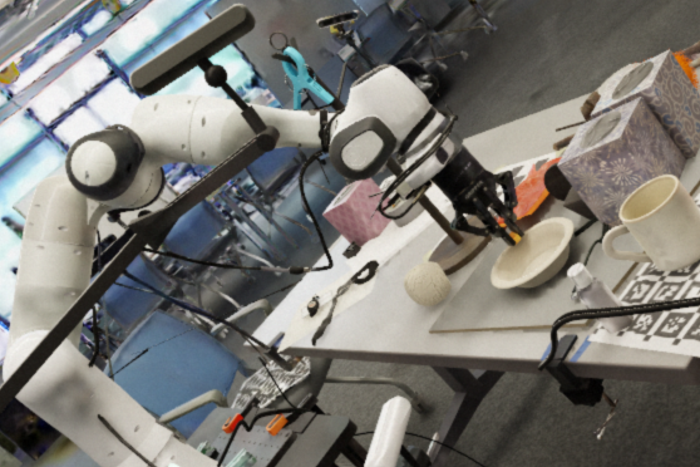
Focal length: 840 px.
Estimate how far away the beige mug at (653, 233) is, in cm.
104.3
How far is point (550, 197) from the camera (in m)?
1.519
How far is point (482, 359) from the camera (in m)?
1.255
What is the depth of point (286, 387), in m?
2.485
